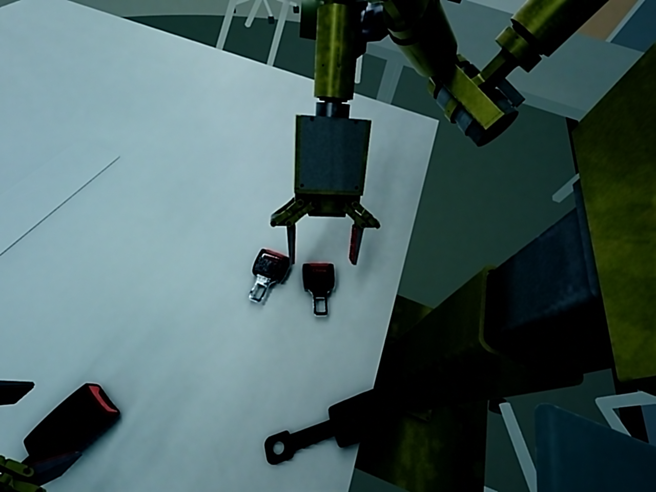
**Question:** does the short black buckle extender seen at (317, 272) exceed 200 millimetres in distance from the camera
**Answer:** yes

**Question:** distance from point (343, 383) to the short black buckle extender seen at (317, 272), in mm? Reply in plain English.
**Answer:** distance from point (343, 383) to the short black buckle extender seen at (317, 272) is roughly 162 millimetres

**Question:** The black seat belt buckle seen at (348, 422) from point (649, 262), distance, in mm? Reply in plain English.
**Answer:** Taking depth into account, the black seat belt buckle seen at (348, 422) and point (649, 262) are 323 millimetres apart.

**Question:** Which is closer to where the photo was taken from, point (649, 262) or the black seat belt buckle seen at (348, 422)? Reply in plain English.
**Answer:** Between the black seat belt buckle seen at (348, 422) and point (649, 262), the nearer to the camera turns out to be point (649, 262).

**Question:** Roughly how far is point (8, 434) from point (514, 350) in the actual scene, in mm? Reply in plain English.
**Answer:** The estimated distance from point (514, 350) to point (8, 434) is 611 millimetres.

